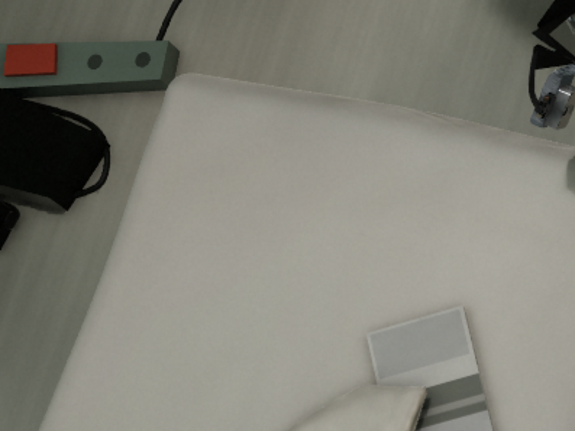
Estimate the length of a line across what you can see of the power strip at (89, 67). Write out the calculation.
Physical span ≈ 6.9 cm
Opposite edges: (88, 42), (90, 93)
Span in pixels = √((90 - 88)² + (93 - 42)²) = 51 px
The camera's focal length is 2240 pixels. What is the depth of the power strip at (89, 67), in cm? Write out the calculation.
Depth = focal length · physical span / span in pixels = 2240 · 6.9 / 51 = 303.1 cm
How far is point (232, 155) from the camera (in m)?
2.442
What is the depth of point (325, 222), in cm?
236.3
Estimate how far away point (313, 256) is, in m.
2.354
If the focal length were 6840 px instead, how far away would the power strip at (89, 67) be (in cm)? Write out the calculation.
Depth = focal length · physical span / span in pixels = 6840 · 6.9 / 51 = 925.4 cm
